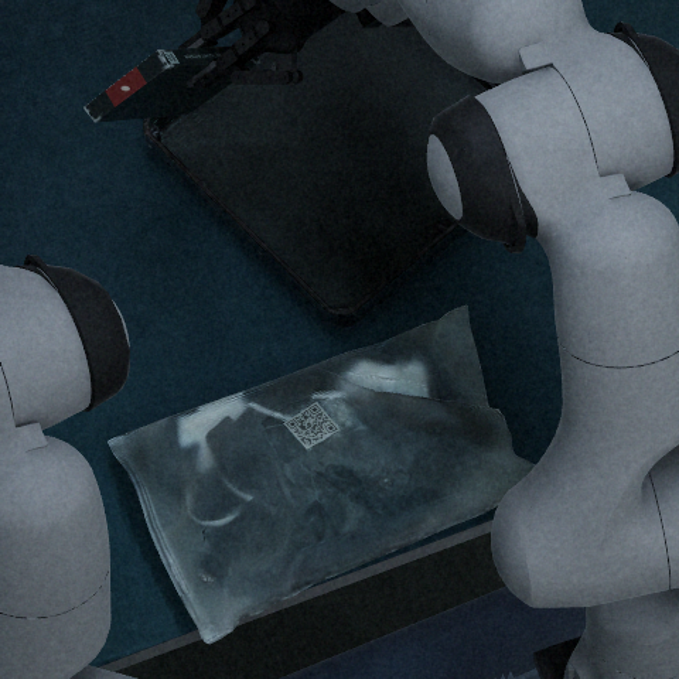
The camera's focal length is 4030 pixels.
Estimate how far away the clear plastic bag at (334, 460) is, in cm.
358.8
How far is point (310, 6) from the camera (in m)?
3.448
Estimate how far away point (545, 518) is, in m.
3.089
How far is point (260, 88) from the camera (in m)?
3.739
